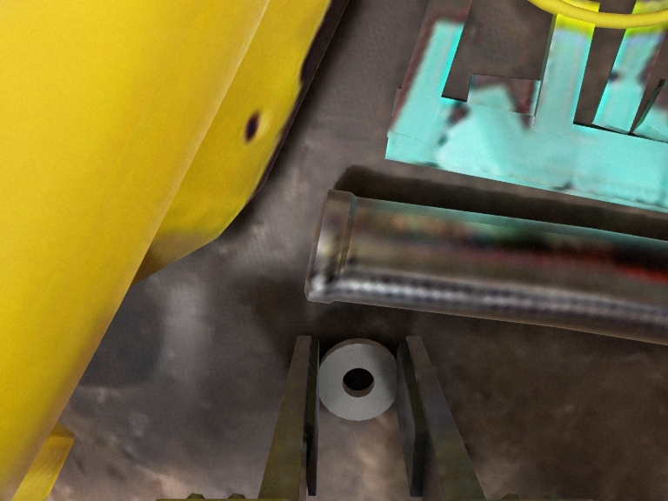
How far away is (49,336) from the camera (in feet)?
0.247

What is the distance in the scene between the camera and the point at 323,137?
16.3cm

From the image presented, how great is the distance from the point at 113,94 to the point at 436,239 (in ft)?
0.294

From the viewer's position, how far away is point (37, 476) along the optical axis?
0.438ft

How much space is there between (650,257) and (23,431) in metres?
0.145

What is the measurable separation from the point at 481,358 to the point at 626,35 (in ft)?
0.343

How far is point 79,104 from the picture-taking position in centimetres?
6.4

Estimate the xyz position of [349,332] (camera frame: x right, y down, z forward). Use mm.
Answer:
(5, 27, 176)

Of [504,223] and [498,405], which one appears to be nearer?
[504,223]

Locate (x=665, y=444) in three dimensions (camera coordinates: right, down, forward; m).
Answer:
(0.112, 0.065, 0.184)

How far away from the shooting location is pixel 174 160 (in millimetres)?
80

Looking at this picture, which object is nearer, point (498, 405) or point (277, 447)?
point (277, 447)

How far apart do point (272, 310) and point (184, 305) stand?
0.028 m

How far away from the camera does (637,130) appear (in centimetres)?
15.9

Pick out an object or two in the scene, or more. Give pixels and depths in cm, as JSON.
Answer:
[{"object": "yellow ring", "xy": [615, 22], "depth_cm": 14.9}, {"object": "light grey washer", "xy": [350, 351], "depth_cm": 16.9}, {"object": "steel pipe", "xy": [363, 259], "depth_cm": 13.6}]

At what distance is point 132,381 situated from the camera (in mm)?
181

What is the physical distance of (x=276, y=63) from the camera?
129 mm

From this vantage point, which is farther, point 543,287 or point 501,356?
point 501,356
